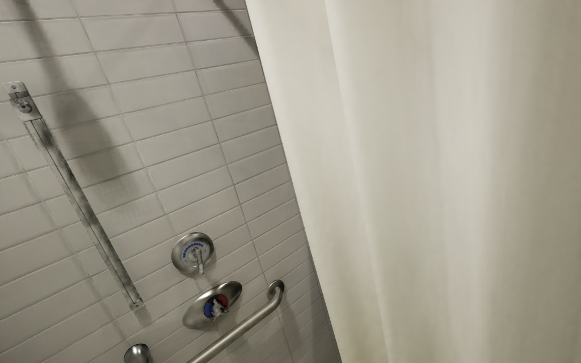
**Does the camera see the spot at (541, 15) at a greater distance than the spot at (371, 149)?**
No.

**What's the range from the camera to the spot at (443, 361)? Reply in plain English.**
The depth is 23.2 inches.

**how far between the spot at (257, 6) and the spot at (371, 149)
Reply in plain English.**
Looks like 13.0 inches.

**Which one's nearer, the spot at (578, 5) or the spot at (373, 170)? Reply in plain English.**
The spot at (578, 5) is closest.

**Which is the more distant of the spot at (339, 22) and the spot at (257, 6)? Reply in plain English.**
The farther one is the spot at (257, 6).

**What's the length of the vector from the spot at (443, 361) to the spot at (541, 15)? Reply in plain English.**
My estimate is 26.7 inches.

